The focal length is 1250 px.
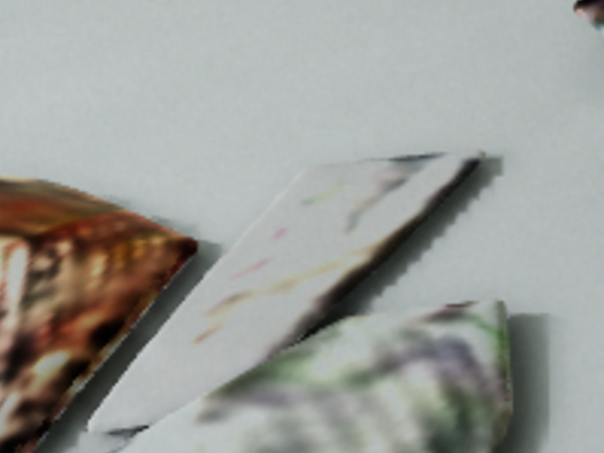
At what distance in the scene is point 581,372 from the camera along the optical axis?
331 millimetres

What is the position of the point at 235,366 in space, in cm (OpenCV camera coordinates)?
(-2.0, 4.2, 38.3)

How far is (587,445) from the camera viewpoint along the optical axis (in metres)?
0.31

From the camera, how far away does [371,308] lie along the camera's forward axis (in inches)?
15.31

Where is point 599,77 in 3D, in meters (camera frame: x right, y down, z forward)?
(0.106, -0.053, 0.436)

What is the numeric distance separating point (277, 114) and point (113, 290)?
0.374ft

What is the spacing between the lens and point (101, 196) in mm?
514

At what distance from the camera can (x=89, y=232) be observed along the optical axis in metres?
0.46

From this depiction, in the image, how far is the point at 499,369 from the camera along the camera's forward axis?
0.33m

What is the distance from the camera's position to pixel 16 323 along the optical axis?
43.2 cm

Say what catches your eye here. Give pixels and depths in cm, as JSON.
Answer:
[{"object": "flat white rectangle", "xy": [223, 338], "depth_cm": 39.7}]

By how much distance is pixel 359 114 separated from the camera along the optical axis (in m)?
0.48
